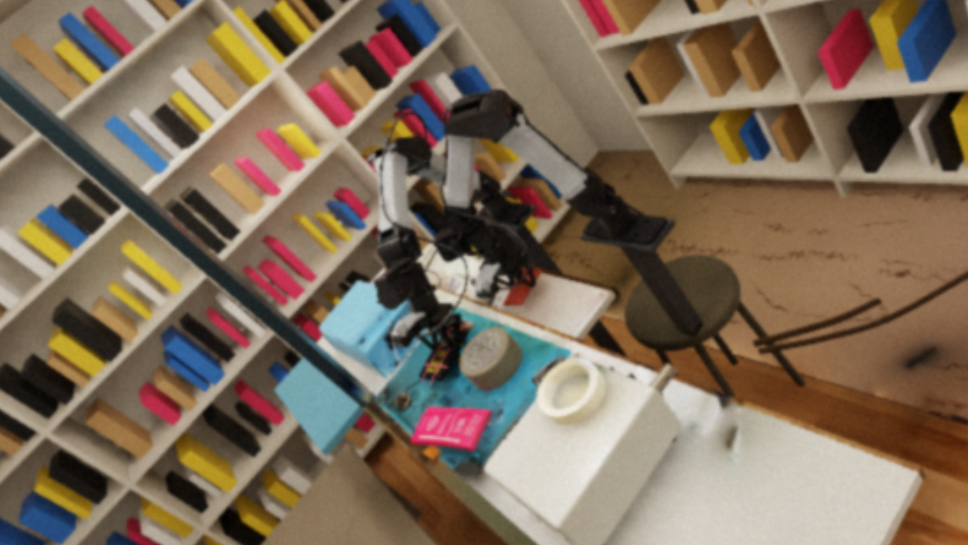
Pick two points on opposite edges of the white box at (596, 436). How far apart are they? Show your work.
Physical size ~ 23.2 cm
Endpoints: (537, 516), (638, 381)
Apparent size = sqrt((638 - 537)**2 + (516 - 381)**2) = 169 px
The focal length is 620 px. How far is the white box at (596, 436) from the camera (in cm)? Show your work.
Depth = focal length * physical size / apparent size = 620 * 23.2 / 169 = 85.1 cm
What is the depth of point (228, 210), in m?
2.44
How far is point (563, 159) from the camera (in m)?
1.23
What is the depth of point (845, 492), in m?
0.73
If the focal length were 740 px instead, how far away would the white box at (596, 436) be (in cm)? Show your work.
Depth = focal length * physical size / apparent size = 740 * 23.2 / 169 = 101.6 cm
